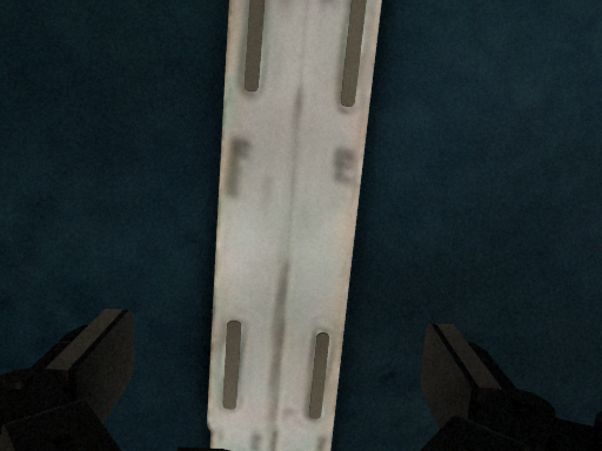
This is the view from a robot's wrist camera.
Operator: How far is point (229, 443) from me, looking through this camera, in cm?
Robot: 23.2
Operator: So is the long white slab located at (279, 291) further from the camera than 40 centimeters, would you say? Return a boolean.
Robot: False
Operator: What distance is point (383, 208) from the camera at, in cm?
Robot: 22.4
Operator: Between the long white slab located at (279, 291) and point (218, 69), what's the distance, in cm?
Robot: 10.0
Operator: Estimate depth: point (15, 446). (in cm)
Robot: 7.1
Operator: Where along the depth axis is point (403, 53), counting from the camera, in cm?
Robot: 20.9
